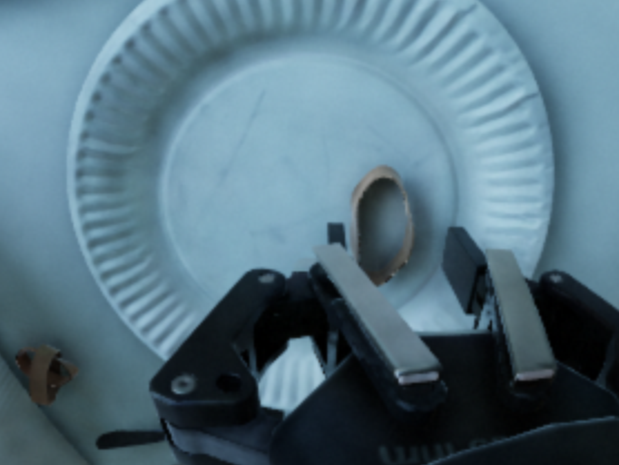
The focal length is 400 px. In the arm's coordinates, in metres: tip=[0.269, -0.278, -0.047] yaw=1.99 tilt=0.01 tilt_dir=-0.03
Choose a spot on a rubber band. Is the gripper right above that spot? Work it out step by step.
Rubber band: at (357, 192)
Where the gripper would land: (390, 232)
Gap right in the image ≈ -0.017 m
Gap up in the image ≈ 0.021 m
Image right, in the arm's axes = (cos(yaw), sin(yaw)) = (cos(1.99), sin(1.99)) = (-0.407, 0.913)
Image up, in the arm's axes = (-sin(yaw), cos(yaw)) = (-0.913, -0.407)
Move = gap right * image right + gap up * image up = -0.017 * (-0.407, 0.913) + 0.021 * (-0.913, -0.407) = (-0.012, -0.024) m
Target = tip + move = (0.269, -0.278) + (-0.012, -0.024) = (0.257, -0.302) m
Distance to move = sqrt((-0.012)^2 + (-0.024)^2) = 0.027 m
Lined up (within 0.02 m)? 0.027 >= 0.02, so no
